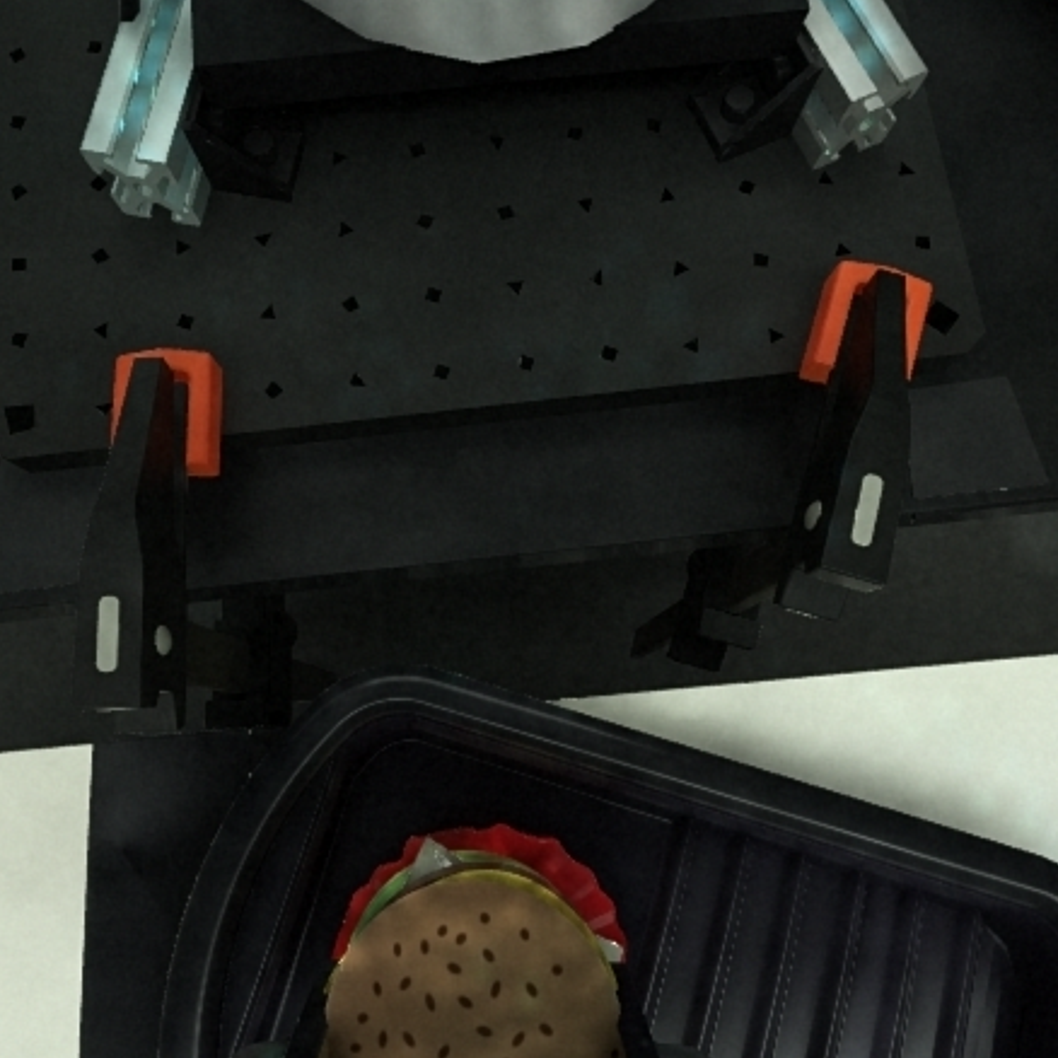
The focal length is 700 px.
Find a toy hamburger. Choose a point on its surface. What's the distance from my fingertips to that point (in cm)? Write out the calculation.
Where the fingertips would meet: at (474, 983), depth ≈ 17.8 cm
Toy hamburger: at (448, 1020), depth ≈ 13.6 cm
Ahead = object depth - fingertip depth = 13.6 - 17.8 = -4.2 cm
Right of the fingertips ≈ -0.4 cm
Down from the fingertips ≈ -1.5 cm
Distance = √(ahead² + right² + down²) = √((-4.2)² + (-0.4)² + (-1.5)²) = 4.5 cm
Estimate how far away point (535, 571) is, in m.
1.036
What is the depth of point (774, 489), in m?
0.218
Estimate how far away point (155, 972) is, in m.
0.212
